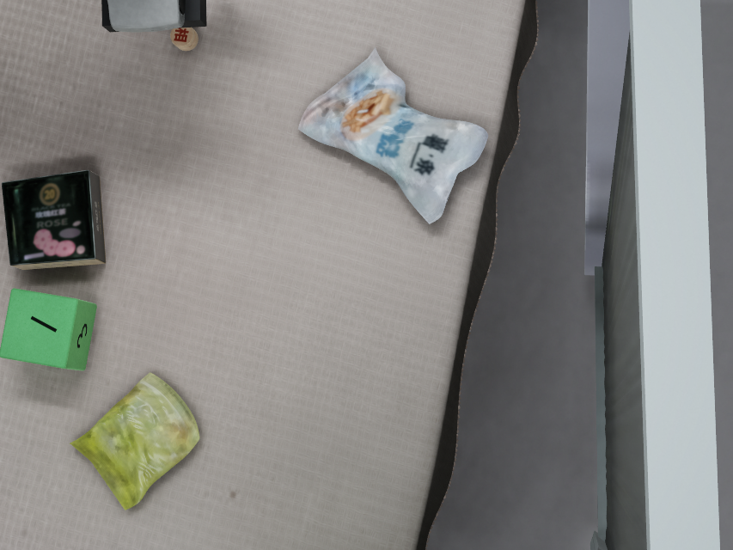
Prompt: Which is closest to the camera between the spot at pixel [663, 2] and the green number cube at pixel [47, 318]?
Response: the spot at pixel [663, 2]

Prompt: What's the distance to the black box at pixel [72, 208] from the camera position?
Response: 168 centimeters

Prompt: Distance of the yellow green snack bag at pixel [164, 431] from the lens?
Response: 167 centimeters

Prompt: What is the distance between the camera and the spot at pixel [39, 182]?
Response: 169 centimeters

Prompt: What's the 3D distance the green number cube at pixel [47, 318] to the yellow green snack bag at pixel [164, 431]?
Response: 16 centimeters

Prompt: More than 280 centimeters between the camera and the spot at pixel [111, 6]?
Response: no

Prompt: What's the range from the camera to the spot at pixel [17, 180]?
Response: 169 centimeters

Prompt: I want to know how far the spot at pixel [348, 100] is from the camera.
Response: 168 centimeters

